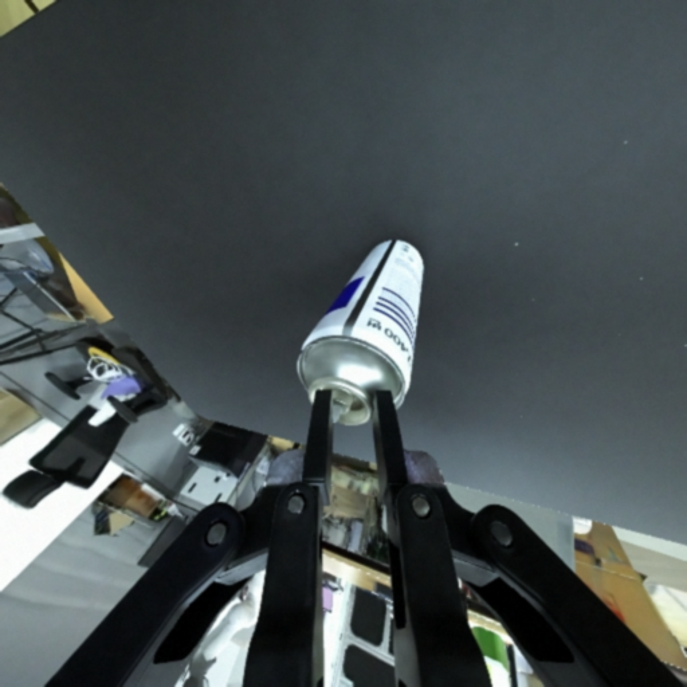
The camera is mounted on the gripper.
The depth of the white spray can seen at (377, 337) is 10.0 cm.
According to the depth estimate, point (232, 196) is 24.5 cm from the camera.
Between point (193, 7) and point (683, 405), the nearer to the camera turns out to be point (193, 7).
